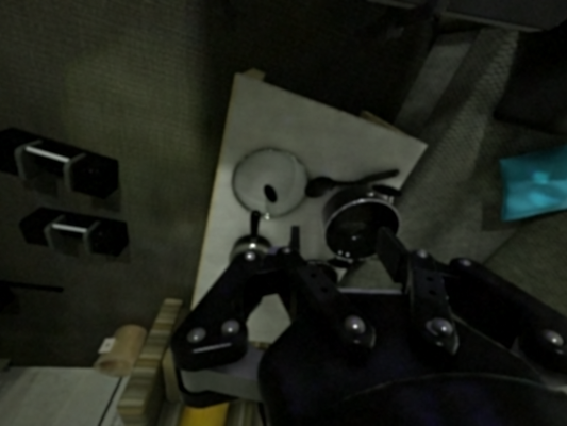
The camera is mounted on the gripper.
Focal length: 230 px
Q1. camera to the clear glass lid at (282, 190) distance pls
A1. Maybe 671 millimetres.

Q2. Q: distance between the teal cushion at (556, 177) and the black serving spoon at (316, 186)?
A2. Roughly 683 millimetres.

Q3. Estimate depth: the teal cushion at (556, 177).
A3. Estimated at 620 millimetres.

Q4. How far back from the lens is the big pot at (360, 219)?
A4. Estimated at 771 millimetres.

Q5. Depth check: is the surface at (189, 98) in front of the black serving spoon at (316, 186) from the camera's point of view? (yes/no)
A5. No.

Q6. Let me know the depth of the small black saucepan at (254, 218).
A6. 641 millimetres from the camera.

Q7. What's the distance to the surface at (173, 380) from the camera position?
A7. Roughly 1406 millimetres.

